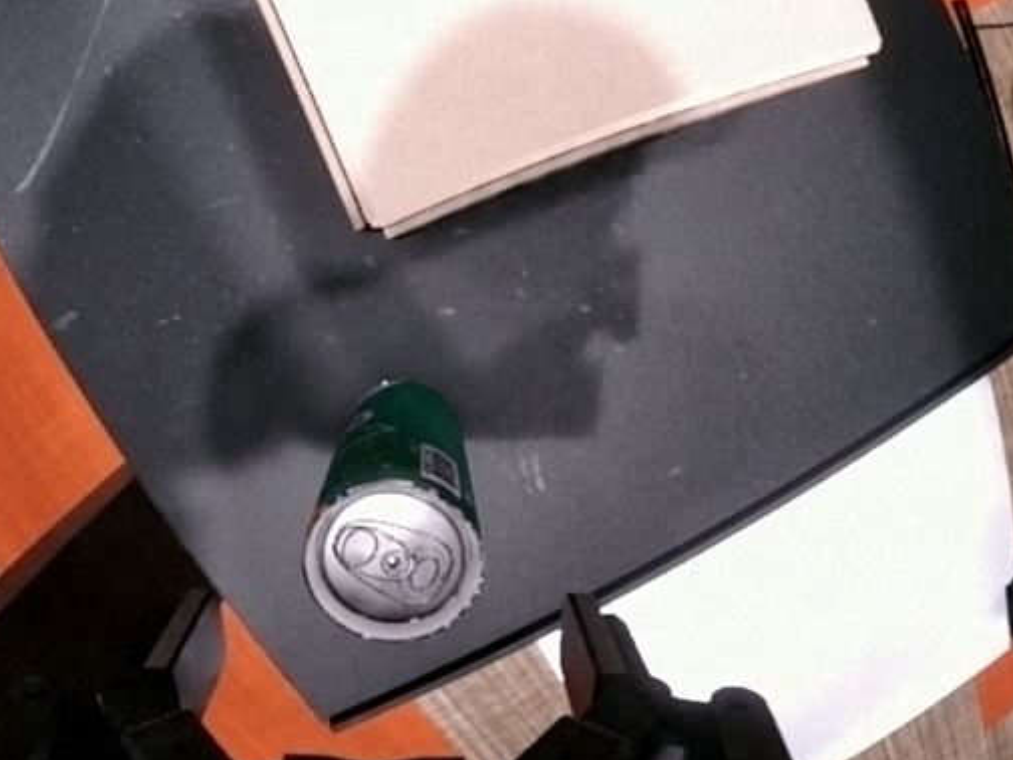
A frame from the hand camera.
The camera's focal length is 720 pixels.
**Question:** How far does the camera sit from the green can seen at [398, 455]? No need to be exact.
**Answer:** 21 centimetres.

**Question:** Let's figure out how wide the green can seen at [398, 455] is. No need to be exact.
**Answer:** 5 centimetres.

